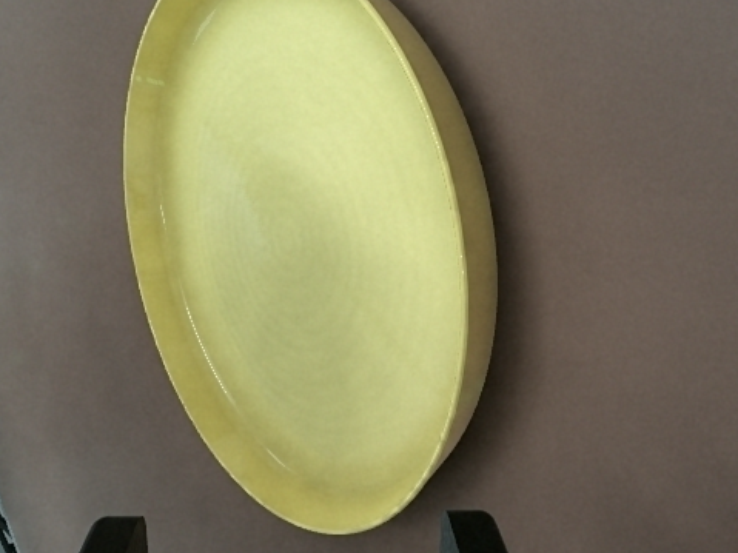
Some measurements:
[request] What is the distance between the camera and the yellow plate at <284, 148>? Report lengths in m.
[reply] The depth is 0.226 m.
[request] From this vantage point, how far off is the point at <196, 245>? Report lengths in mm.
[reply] About 285 mm.
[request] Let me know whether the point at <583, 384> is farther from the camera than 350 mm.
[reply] No
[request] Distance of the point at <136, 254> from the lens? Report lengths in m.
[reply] I'd say 0.294 m.
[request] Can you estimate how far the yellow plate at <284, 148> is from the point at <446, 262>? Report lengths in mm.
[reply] ~74 mm
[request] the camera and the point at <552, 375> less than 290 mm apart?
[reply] Yes
